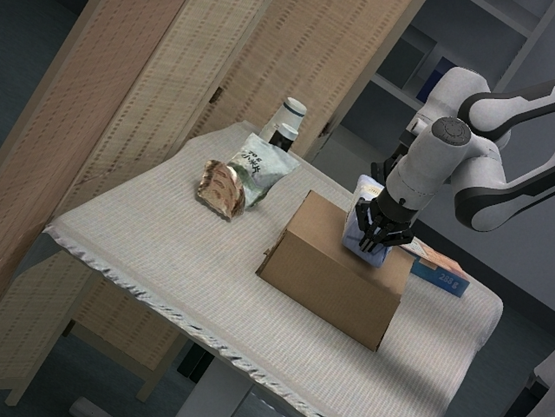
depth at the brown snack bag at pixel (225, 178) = 4.17 m
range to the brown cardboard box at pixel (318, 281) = 3.91 m
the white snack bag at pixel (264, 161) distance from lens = 4.24 m
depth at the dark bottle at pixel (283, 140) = 4.27 m
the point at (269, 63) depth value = 4.91 m
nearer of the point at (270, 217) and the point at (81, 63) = the point at (81, 63)
